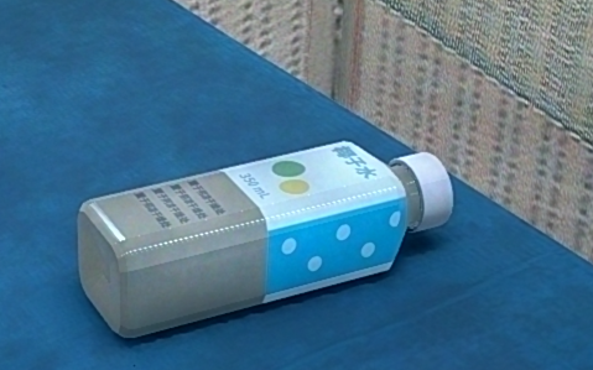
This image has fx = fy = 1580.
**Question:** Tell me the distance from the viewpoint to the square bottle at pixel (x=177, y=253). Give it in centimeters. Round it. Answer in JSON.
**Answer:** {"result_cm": 76}

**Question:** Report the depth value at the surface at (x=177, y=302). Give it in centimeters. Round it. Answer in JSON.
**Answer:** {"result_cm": 77}

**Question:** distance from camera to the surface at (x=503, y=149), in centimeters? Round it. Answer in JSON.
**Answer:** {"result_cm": 138}

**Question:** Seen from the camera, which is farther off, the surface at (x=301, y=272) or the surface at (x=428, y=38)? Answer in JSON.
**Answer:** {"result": "surface at (x=428, y=38)"}

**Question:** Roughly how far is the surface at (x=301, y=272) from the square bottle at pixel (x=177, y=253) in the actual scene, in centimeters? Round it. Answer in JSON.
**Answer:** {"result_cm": 7}

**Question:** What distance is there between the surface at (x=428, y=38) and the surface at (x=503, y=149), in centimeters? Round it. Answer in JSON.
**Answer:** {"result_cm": 17}

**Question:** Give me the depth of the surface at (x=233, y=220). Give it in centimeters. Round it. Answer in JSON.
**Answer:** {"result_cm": 77}

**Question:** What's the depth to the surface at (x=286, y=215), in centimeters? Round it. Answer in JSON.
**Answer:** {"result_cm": 78}

